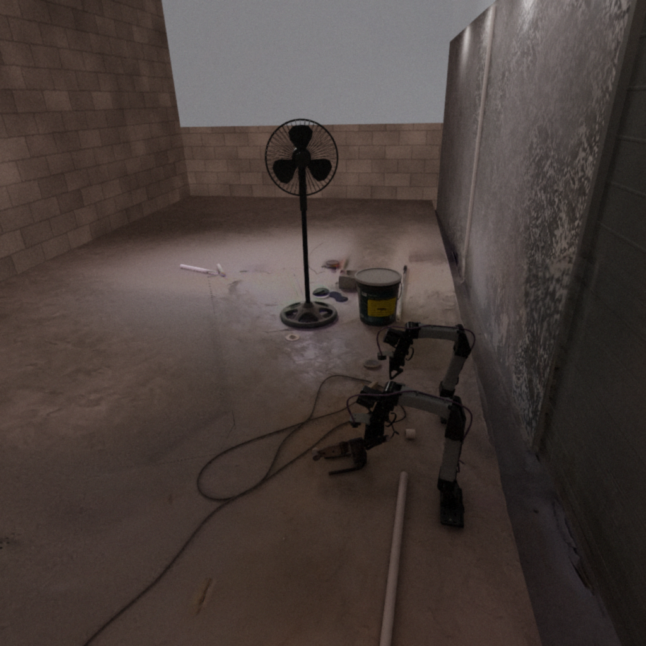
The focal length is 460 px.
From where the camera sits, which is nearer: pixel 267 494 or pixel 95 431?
pixel 267 494

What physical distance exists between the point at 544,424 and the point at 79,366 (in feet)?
8.700

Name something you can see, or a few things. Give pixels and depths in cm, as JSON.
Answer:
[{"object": "black stand", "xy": [320, 309], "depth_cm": 334.7}, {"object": "long white pipe", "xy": [395, 556], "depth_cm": 156.5}, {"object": "dark green pail", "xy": [382, 305], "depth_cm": 312.9}]

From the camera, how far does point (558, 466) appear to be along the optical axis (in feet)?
6.592

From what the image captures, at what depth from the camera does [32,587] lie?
153.1 centimetres

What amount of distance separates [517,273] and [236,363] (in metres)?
1.745

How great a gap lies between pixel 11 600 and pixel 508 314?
2692 millimetres

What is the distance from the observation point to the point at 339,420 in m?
2.287

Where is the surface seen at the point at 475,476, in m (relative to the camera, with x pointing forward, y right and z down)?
(1.927, 0.642, 0.647)

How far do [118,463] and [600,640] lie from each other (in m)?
1.939

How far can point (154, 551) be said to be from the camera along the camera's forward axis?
1642 mm

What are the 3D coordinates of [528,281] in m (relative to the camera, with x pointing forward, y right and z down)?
(2.417, 1.085, -0.222)

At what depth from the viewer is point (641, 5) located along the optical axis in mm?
1435

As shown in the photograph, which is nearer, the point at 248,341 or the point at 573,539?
the point at 573,539

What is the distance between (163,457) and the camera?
6.830 ft

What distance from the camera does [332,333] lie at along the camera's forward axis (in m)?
3.139

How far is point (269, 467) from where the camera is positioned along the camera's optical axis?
2.007m

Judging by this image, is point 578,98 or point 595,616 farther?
point 578,98
